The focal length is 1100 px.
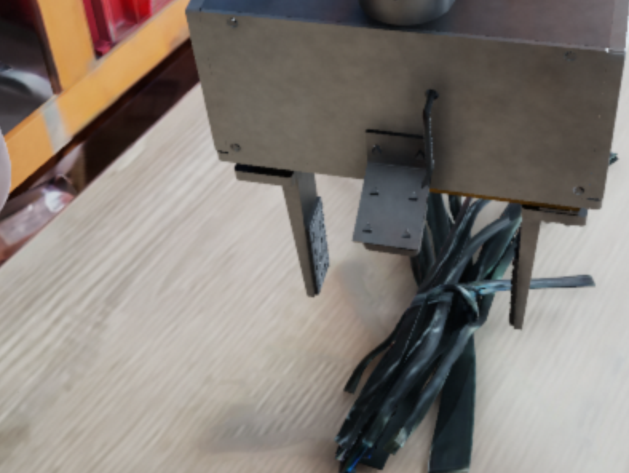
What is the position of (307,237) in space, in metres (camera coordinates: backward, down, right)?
(-0.521, 0.000, -0.003)

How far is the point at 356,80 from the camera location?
0.421 meters

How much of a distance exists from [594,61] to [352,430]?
0.224m

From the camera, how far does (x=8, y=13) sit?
80.2 cm

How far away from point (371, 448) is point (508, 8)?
0.759 ft

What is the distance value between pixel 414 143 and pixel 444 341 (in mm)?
179

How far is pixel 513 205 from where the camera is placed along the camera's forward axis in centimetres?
64.6

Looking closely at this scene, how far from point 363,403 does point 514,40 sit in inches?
8.44

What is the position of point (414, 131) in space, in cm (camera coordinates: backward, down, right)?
(-43.4, -4.2, 4.0)

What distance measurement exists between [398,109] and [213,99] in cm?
7.8

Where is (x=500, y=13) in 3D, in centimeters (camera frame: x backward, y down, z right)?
(-39.9, -8.2, 6.8)

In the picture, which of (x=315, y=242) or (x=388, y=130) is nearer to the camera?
(x=388, y=130)

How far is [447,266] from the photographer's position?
0.606 m

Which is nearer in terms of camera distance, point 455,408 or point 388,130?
point 388,130

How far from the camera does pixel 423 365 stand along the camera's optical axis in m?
0.553

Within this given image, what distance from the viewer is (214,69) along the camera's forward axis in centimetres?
43.7

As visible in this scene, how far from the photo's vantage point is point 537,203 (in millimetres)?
454

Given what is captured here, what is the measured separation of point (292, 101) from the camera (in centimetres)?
43.9

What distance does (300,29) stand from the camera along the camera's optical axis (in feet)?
1.342

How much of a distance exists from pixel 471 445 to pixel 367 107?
0.663 feet
